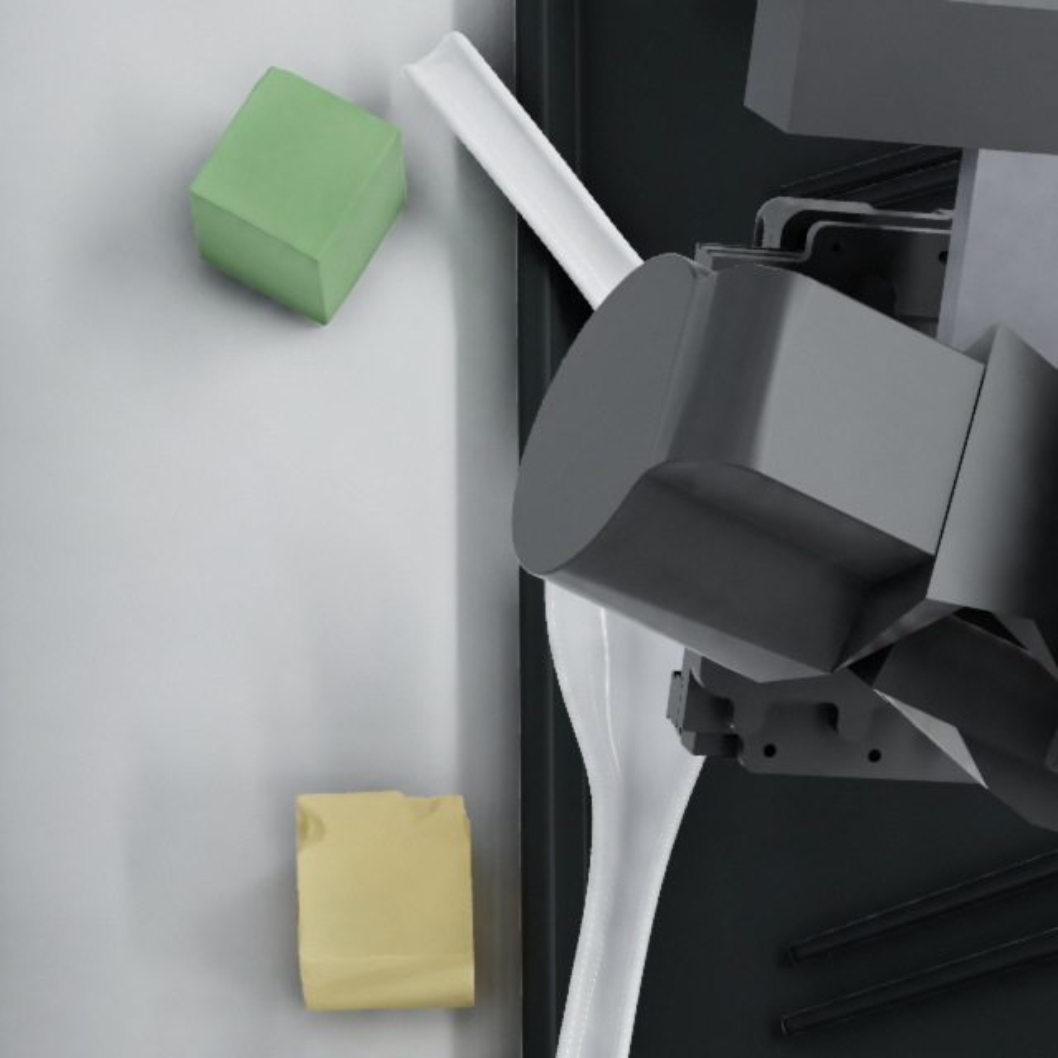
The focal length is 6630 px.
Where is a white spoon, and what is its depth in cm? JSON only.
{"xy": [491, 116], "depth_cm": 136.6}
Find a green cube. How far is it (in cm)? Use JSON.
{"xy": [301, 209], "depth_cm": 134.3}
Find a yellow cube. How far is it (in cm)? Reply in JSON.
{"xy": [419, 934], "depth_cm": 128.2}
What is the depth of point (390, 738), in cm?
133.4
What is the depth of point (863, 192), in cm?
137.8
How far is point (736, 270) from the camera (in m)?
1.051
